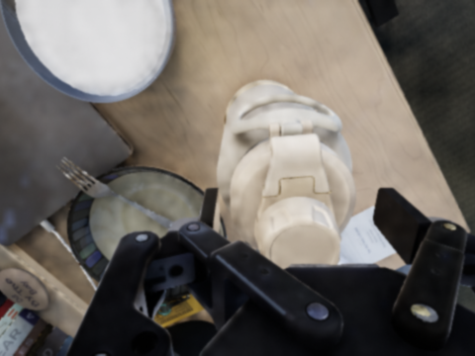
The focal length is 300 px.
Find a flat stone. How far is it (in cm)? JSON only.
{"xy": [13, 283], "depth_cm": 44.8}
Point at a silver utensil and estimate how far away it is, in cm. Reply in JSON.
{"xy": [103, 189], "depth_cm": 35.3}
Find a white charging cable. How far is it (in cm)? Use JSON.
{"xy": [49, 228], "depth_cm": 42.7}
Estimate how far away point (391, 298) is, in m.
0.084
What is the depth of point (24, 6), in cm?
27.0
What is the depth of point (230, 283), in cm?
9.4
